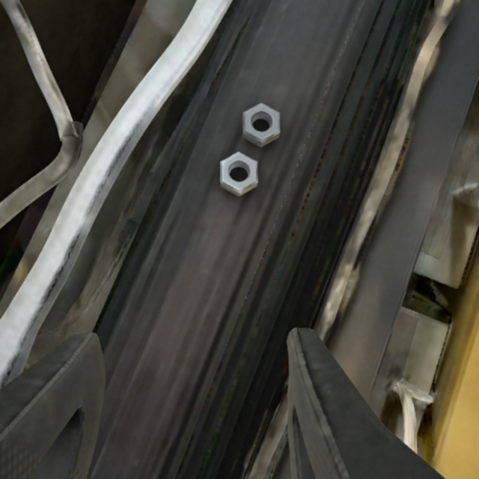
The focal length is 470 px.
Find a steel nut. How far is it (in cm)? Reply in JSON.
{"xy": [237, 188], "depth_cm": 21.7}
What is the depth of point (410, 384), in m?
0.336
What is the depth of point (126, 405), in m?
0.208
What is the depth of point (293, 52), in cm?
23.9
